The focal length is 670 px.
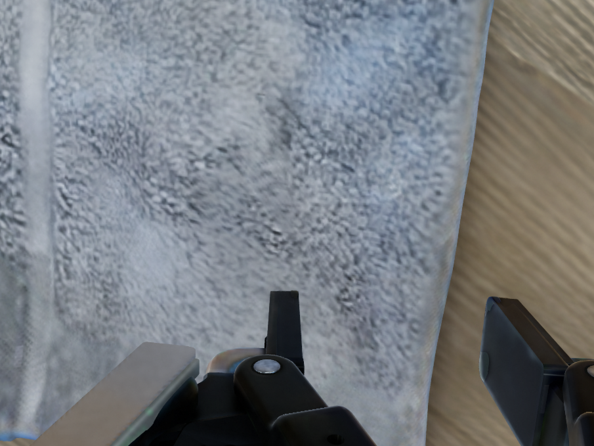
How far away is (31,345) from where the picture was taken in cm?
23.0

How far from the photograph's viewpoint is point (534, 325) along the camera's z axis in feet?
0.497

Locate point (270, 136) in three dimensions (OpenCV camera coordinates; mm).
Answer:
(-8, -25, 198)

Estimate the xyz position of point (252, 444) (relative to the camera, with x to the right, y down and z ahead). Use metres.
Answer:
(-0.008, 0.039, 0.118)

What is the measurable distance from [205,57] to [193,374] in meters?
0.103

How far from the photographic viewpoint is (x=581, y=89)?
0.201 m

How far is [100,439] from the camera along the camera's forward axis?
9.3 centimetres

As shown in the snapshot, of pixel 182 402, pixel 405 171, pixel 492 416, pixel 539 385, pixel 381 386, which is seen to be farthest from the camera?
pixel 492 416

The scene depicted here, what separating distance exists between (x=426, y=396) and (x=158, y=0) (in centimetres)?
14.1

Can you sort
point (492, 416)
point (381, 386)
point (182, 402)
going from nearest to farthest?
point (182, 402), point (381, 386), point (492, 416)

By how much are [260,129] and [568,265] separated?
0.108m

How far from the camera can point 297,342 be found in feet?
0.453

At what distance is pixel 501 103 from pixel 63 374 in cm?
16.9

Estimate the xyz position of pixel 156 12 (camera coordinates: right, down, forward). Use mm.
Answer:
(-40, -60, 190)

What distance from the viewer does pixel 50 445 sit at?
90mm

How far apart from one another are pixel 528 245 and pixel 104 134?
0.138m

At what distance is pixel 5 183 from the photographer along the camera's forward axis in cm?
21.3

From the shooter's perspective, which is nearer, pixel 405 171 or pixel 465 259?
pixel 405 171

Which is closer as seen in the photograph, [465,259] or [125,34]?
[125,34]

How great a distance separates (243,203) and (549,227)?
0.318 feet

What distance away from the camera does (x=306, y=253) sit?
206mm

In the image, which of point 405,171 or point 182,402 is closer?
point 182,402

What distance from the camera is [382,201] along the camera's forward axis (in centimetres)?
19.4
